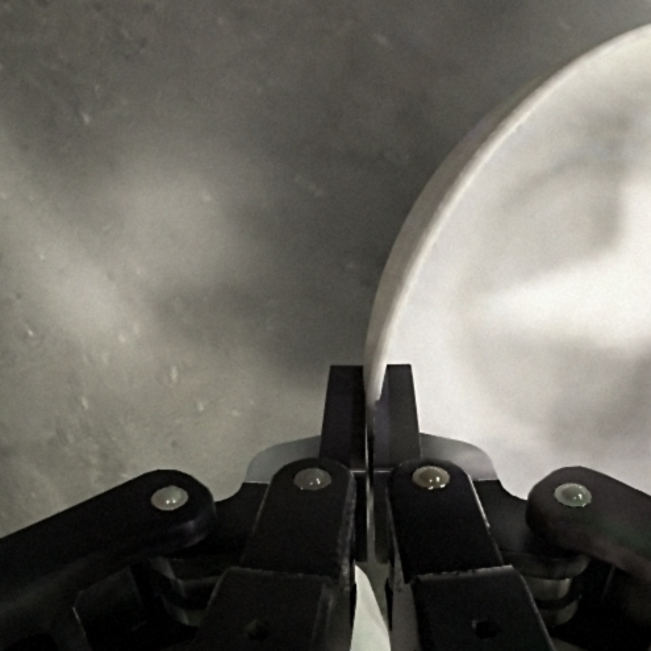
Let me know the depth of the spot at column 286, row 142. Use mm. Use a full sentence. Seen from the camera, the spot at column 286, row 142 lies at a depth of 206 mm.
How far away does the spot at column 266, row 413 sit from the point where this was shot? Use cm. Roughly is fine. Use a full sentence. In camera coordinates, the spot at column 266, row 413 has a depth of 25 cm.
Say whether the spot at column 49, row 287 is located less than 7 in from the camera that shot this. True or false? false
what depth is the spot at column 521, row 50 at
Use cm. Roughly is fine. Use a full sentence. The spot at column 521, row 50 has a depth from the camera of 20 cm.
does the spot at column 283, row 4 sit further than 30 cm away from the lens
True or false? false
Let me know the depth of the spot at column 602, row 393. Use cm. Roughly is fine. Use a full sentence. Seen from the camera, the spot at column 602, row 393 lies at a depth of 19 cm.
